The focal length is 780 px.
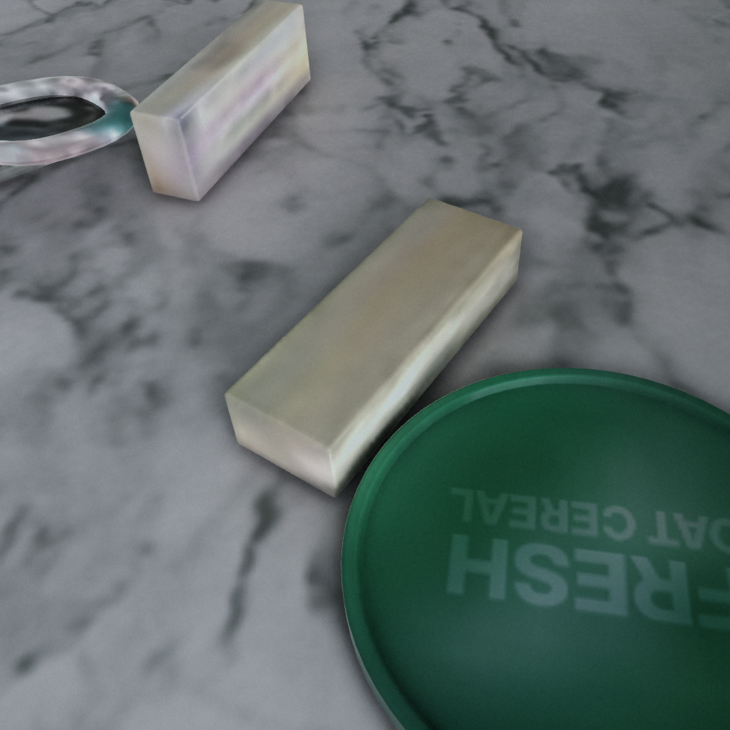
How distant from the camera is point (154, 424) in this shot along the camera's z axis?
0.163 metres

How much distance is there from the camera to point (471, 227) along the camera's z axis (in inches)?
6.96

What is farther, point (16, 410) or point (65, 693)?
point (16, 410)

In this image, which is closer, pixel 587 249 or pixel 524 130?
pixel 587 249

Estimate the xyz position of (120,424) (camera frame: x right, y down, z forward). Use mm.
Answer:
(-51, 12, 163)

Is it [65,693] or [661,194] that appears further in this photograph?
[661,194]

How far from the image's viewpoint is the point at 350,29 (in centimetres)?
28.8

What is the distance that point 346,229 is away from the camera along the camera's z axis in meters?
0.205

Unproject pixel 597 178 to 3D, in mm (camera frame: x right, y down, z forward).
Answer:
(64, -51, 215)

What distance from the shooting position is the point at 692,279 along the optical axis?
185 millimetres

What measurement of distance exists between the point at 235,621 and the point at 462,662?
0.127ft

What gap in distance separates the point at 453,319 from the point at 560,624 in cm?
6.4

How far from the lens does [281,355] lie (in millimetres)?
152

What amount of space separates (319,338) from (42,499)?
0.062m

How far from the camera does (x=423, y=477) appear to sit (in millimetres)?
144

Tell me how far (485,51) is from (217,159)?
11.0cm

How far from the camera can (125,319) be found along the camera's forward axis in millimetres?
186
